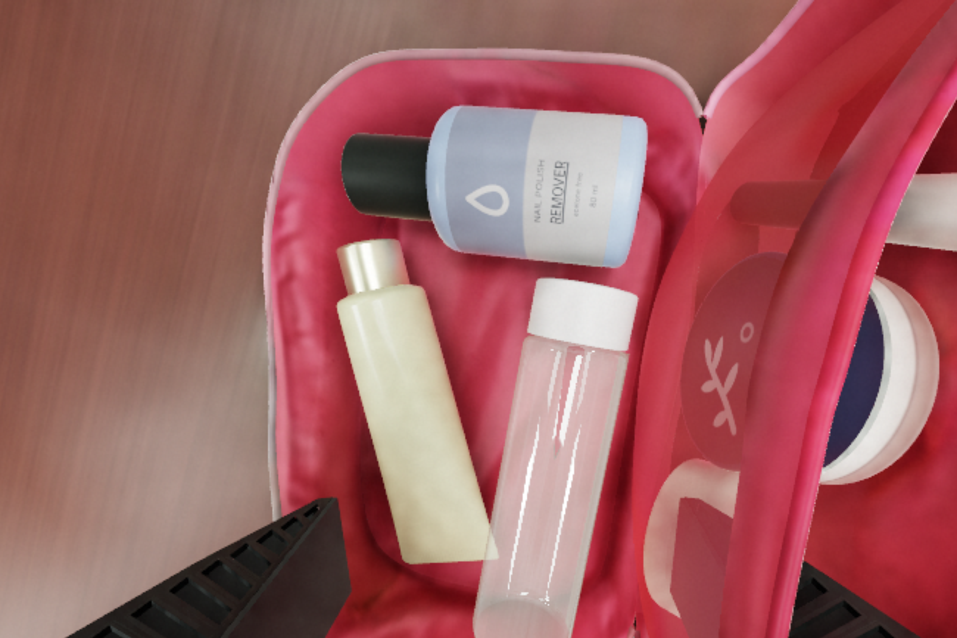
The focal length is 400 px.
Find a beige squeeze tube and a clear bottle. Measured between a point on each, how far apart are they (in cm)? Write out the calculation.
Beige squeeze tube: pixel (436, 445), depth ≈ 15.0 cm
Clear bottle: pixel (539, 542), depth ≈ 12.7 cm
Gap in the image plane ≈ 4.6 cm
Depth gap = 15.0 - 12.7 = 2.3 cm
Distance = √(gap in the image plane² + depth gap²) = √(4.6² + 2.3²) = 5.1 cm
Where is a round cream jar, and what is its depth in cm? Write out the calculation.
Pixel: (912, 327)
Edges: (866, 478), (914, 299)
Size in pixels = √((914 - 866)² + (478 - 299)²) = 185 px
Actual size ≈ 3.9 cm
Depth = focal length · actual size / size in pixels = 400 · 3.9 / 185 = 8.4 cm
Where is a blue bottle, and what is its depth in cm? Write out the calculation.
Pixel: (502, 159)
Edges: (427, 175), (640, 193)
Size in pixels = √((640 - 427)² + (193 - 175)²) = 214 px
Actual size ≈ 6.1 cm
Depth = focal length · actual size / size in pixels = 400 · 6.1 / 214 = 11.4 cm
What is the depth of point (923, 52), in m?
0.06
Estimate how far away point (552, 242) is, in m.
0.12
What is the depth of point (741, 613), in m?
0.06
